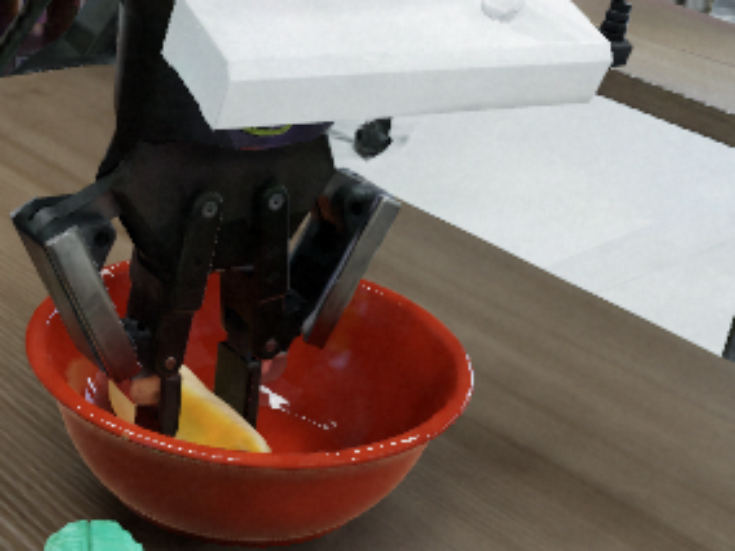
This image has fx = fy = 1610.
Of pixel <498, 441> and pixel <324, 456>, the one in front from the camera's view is pixel <324, 456>.
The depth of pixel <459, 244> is 83.4 cm.
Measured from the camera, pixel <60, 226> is 50.5 cm away.
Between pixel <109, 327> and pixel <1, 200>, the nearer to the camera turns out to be pixel <109, 327>.
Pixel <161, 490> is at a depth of 53.4 cm.
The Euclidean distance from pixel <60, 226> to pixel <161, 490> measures 9.5 cm.
